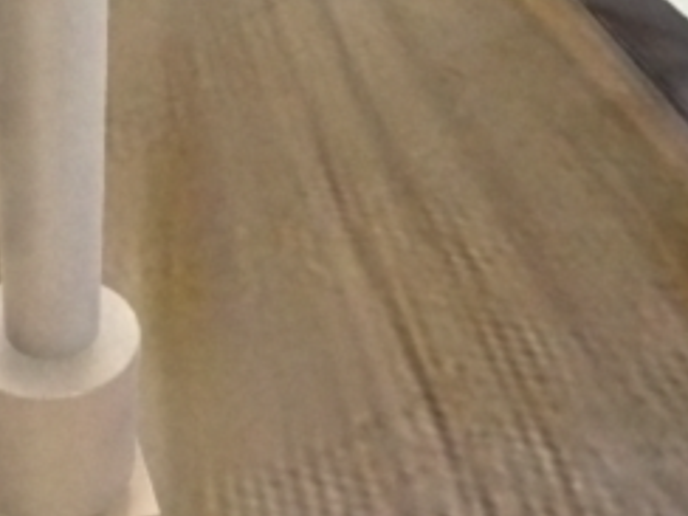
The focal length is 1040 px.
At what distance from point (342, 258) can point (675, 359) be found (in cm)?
8.2

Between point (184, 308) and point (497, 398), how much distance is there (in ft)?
0.247

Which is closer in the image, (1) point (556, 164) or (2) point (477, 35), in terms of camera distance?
(1) point (556, 164)

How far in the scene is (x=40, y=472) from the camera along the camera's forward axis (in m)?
0.154

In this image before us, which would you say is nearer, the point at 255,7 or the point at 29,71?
the point at 29,71

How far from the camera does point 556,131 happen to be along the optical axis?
34.8 centimetres

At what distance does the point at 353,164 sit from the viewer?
31.7 centimetres

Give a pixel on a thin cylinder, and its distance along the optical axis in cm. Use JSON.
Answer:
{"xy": [40, 52], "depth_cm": 11.8}

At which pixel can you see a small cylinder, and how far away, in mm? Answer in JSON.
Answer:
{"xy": [74, 407], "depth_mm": 147}

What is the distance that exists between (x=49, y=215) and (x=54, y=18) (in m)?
0.029

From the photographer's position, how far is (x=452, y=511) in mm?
219

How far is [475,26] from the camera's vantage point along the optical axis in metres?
0.403

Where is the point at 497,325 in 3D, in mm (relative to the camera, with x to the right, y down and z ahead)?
(36, 16, 268)

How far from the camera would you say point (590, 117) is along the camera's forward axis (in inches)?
14.10

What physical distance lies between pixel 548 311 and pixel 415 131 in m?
0.086

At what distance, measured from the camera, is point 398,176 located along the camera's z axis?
0.315 m

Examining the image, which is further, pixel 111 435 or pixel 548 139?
pixel 548 139

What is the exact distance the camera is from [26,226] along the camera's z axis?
0.134 meters

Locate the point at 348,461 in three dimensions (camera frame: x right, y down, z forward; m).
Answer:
(0.000, 0.043, 0.224)
